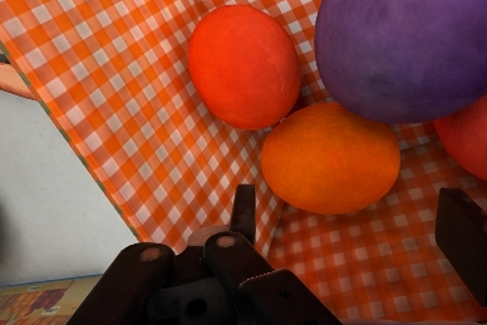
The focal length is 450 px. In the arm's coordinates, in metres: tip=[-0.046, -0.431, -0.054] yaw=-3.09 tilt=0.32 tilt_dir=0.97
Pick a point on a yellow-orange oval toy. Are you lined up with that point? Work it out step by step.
Yellow-orange oval toy: at (364, 154)
Going straight down, the gripper lands at: (344, 185)
Error right in the picture ≈ 0.007 m
Error up in the picture ≈ 0.011 m
Picture right, in the arm's axes = (cos(yaw), sin(yaw)) = (cos(-3.09), sin(-3.09)) = (-0.999, -0.052)
Picture up, in the arm's axes = (-sin(yaw), cos(yaw)) = (0.052, -0.999)
Move = error right × picture right + error up × picture up = 0.007 × (-0.999, -0.052) + 0.011 × (0.052, -0.999) = (-0.006, -0.011) m
Goal = tip + move = (-0.046, -0.431) + (-0.006, -0.011) = (-0.052, -0.442) m
Length of the move = √((-0.006)² + (-0.011)²) = 0.013 m
Lined up (within 0.02 m)? 0.013 < 0.02, so yes
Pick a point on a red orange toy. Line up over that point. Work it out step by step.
Red orange toy: at (259, 87)
Going straight down, the gripper lands at: (344, 185)
Error right in the picture ≈ -0.035 m
Error up in the picture ≈ 0.036 m
Picture right, in the arm's axes = (cos(yaw), sin(yaw)) = (cos(-3.09), sin(-3.09)) = (-0.999, -0.052)
Picture up, in the arm's axes = (-sin(yaw), cos(yaw)) = (0.052, -0.999)
Move = error right × picture right + error up × picture up = -0.035 × (-0.999, -0.052) + 0.036 × (0.052, -0.999) = (0.037, -0.034) m
Goal = tip + move = (-0.046, -0.431) + (0.037, -0.034) = (-0.009, -0.465) m
Length of the move = √(0.037² + (-0.034)²) = 0.050 m
Lined up already (within 0.02 m)? 0.050 ≥ 0.02, so no
